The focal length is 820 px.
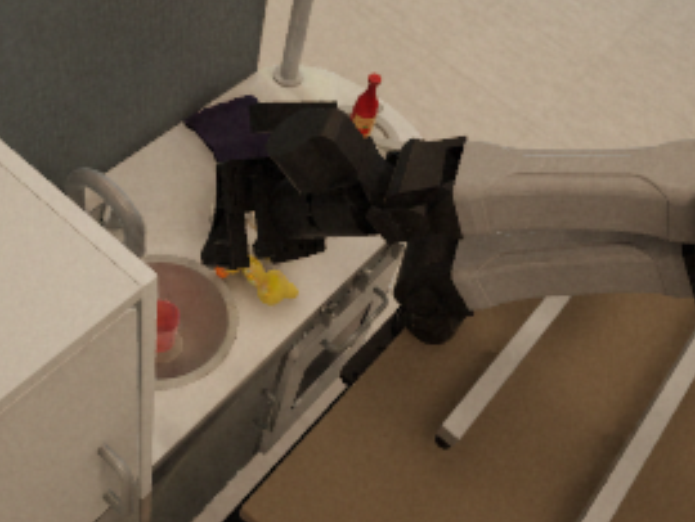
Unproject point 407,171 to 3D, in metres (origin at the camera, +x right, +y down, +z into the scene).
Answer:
(0.049, -0.074, 0.662)

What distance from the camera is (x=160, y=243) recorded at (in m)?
0.932

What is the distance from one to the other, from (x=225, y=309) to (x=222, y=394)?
10.2 cm

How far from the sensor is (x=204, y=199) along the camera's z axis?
97.7 cm

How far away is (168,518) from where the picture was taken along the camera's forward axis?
3.477 feet

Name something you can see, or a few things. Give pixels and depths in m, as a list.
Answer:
- yellow toy [268,286]: 0.892 m
- spout [132,240]: 0.782 m

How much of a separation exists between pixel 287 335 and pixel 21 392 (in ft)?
1.554

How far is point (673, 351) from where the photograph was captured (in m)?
0.872

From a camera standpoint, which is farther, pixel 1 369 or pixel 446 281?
pixel 446 281

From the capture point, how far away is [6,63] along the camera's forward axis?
28.66 inches

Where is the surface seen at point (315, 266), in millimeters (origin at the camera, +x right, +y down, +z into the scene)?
(-37, 5, 956)

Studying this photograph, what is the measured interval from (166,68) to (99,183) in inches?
9.08

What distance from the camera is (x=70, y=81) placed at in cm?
81.4

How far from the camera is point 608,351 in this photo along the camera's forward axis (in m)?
0.855

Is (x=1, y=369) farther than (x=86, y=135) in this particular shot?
No

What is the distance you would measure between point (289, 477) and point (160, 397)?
0.614 feet

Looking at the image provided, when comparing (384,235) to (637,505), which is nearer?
(384,235)

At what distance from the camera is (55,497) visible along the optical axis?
1.929 ft
